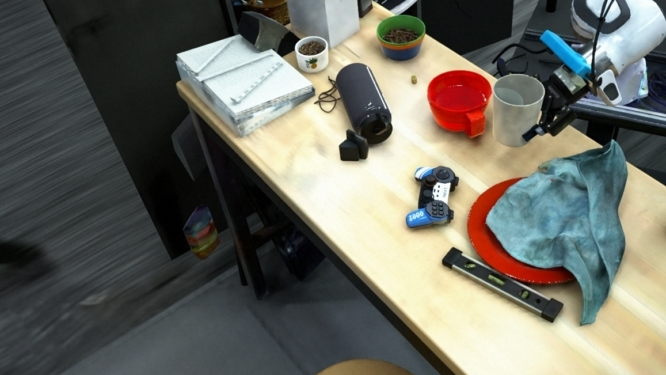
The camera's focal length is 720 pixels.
Question: The small black block @ (352, 150) is how far from the camera?
A: 1.55m
B: 0.86m
Answer: A: 1.55m

Question: Work out how far the white cup @ (509, 127) is from the camera's viewpoint.
A: 2.96m
B: 1.41m
C: 0.67m
D: 6.22m
Answer: B: 1.41m

Question: Which is nearer in depth, the point at (251, 286) or the dark water bottle @ (359, 86)?
A: the dark water bottle @ (359, 86)
B: the point at (251, 286)
Answer: A: the dark water bottle @ (359, 86)

Question: ok so the black grey case @ (257, 29) and the teal towel @ (578, 239), which one is further away from the camera in this shot
A: the black grey case
B: the teal towel
Answer: A: the black grey case

Question: Is the point at (434, 37) set back farther from the camera than the point at (407, 143)?
A: Yes
B: No
Answer: A: Yes

Question: How far from the camera would you say the point at (300, 23) is?
A: 1.35m
B: 1.89m
C: 0.68m
D: 0.96m
Answer: B: 1.89m

